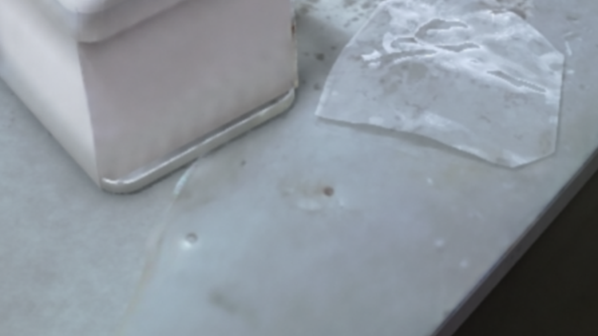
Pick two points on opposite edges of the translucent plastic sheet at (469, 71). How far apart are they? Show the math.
Physical size ≈ 14.4 cm
Endpoints: (350, 40), (560, 96)
Size in the image = √((560 - 350)² + (96 - 40)²) = 217 px
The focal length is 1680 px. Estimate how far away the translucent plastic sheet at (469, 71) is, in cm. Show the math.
Distance from the camera = focal length × physical size / size in the image = 1680 × 14.4 / 217 = 111.5 cm
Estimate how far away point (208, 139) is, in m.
1.050
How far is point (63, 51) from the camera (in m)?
0.977
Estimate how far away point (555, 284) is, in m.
1.144
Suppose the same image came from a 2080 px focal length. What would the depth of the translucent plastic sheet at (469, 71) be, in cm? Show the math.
Distance from the camera = focal length × physical size / size in the image = 2080 × 14.4 / 217 = 138.0 cm
